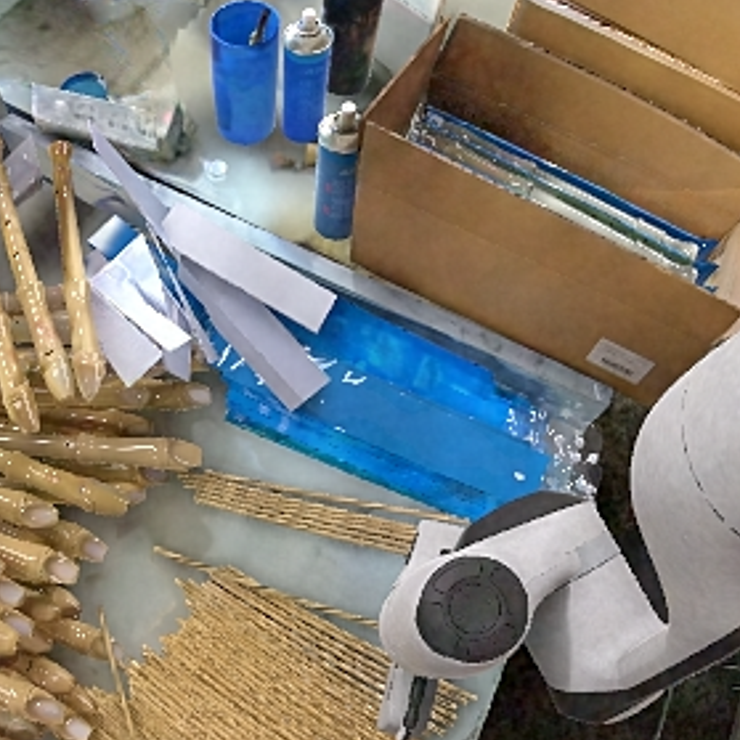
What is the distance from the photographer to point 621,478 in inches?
58.94

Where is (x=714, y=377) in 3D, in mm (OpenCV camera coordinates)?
(145, 5, 301)

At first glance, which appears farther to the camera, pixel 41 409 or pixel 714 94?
pixel 41 409

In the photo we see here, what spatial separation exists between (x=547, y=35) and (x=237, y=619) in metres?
0.650

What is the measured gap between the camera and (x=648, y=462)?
34.2 centimetres

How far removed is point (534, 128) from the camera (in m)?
0.768

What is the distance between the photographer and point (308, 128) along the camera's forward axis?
853 mm

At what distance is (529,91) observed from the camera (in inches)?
28.88

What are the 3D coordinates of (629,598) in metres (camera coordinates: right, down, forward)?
(0.177, 0.164, 0.504)

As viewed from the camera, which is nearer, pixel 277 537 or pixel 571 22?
pixel 571 22

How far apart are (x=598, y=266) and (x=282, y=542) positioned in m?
0.416

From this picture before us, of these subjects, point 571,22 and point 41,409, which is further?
point 41,409

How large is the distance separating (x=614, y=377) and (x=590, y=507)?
26.7 centimetres

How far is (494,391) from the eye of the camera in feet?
2.749

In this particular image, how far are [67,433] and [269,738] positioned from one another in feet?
1.191

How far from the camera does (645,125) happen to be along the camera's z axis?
69.8 cm

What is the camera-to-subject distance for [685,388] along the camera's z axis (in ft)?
1.072
